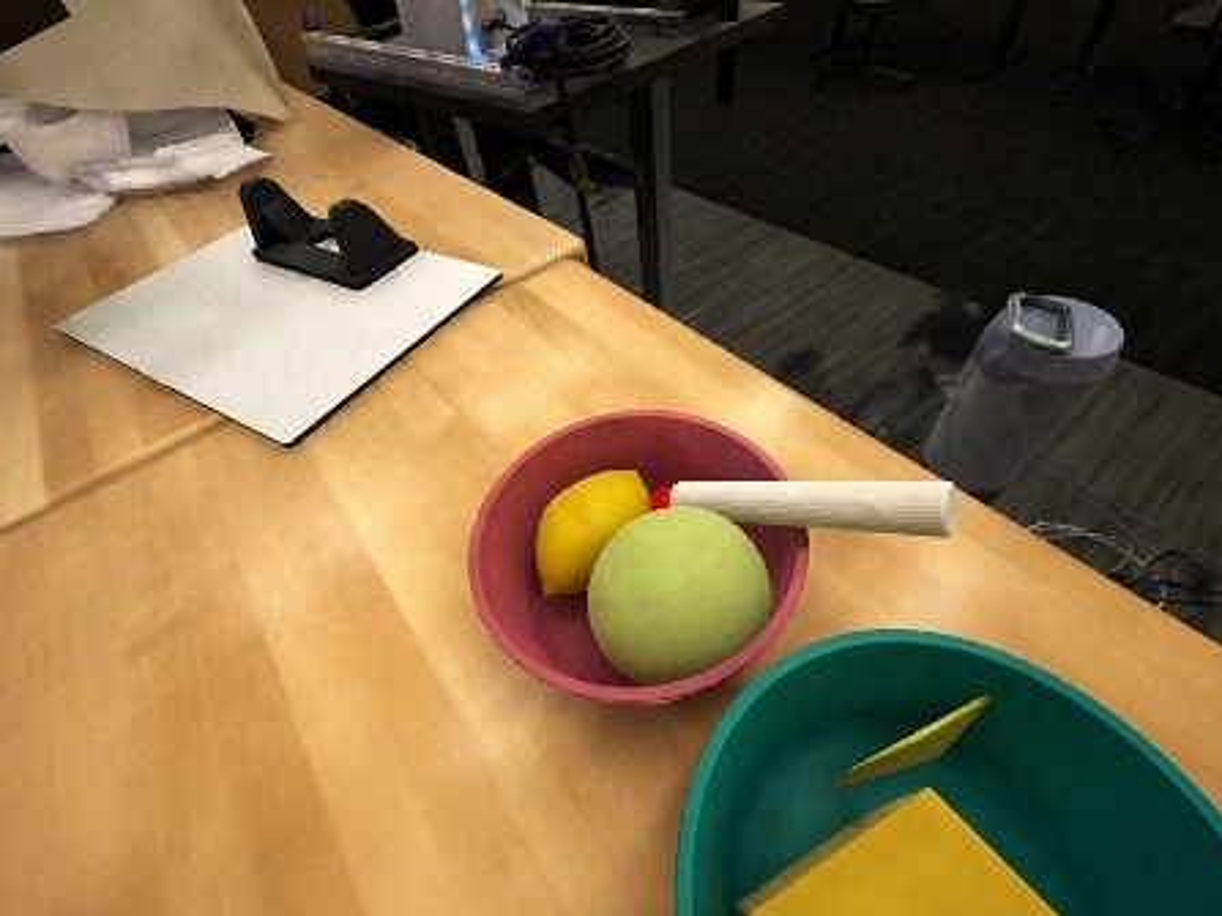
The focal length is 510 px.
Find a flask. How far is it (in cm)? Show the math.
Position in the image: (1078, 354)
Edges: (971, 353), (1058, 426)
Span in the image = sqrt((1058 - 971)^2 + (426 - 353)^2) = 114 px
Physical span ≈ 8.4 cm
Distance from the camera = focal length * physical span / span in the image = 510 * 8.4 / 114 = 37.6 cm
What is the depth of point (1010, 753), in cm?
14.6
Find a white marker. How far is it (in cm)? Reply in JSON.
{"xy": [744, 507], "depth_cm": 17.9}
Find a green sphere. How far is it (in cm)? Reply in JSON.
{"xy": [657, 589], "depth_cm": 15.1}
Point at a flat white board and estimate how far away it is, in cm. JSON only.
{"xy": [282, 384], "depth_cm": 32.8}
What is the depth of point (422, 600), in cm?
23.0
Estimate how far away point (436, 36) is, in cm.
71.4
